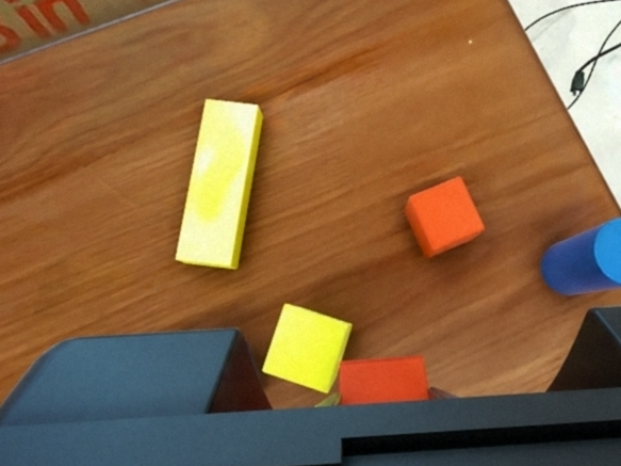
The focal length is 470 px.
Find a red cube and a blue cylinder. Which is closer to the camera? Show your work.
Red cube: at (453, 207), depth ≈ 23.4 cm
Blue cylinder: at (592, 263), depth ≈ 20.2 cm
Comparison: 20.2 < 23.4
Closer: blue cylinder
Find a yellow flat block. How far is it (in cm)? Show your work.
Position in the image: (222, 229)
Opposite edges: (206, 265), (233, 102)
Size in the image = √((233 − 206)² + (265 − 102)²) = 165 px
Real size ≈ 9.0 cm
Distance = focal length × real size / size in the image = 470 × 9.0 / 165 = 25.6 cm
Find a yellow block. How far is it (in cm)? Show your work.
Position in the image: (294, 358)
Opposite edges: (296, 382), (319, 313)
Size in the image = √((319 − 296)² + (382 − 313)²) = 73 px
Real size ≈ 2.9 cm
Distance = focal length × real size / size in the image = 470 × 2.9 / 73 = 18.7 cm
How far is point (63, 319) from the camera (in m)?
0.249
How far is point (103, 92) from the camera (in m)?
0.273
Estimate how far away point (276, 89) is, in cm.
27.5
